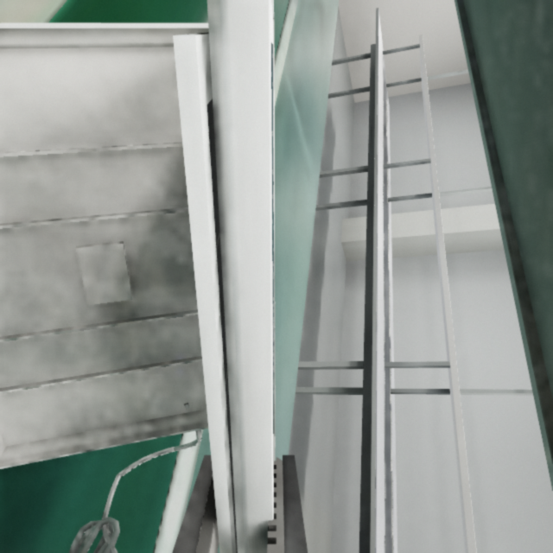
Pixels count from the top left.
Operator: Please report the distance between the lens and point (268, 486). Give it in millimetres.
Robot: It's 110 millimetres away.
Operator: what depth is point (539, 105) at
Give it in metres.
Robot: Its depth is about 0.538 metres.
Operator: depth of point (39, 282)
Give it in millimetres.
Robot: About 235 millimetres from the camera.
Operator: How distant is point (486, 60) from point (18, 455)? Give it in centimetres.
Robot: I get 94.8 centimetres.
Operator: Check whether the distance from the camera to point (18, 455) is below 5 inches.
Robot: no
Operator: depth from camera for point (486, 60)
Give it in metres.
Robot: Point (486, 60) sits about 0.874 metres away.
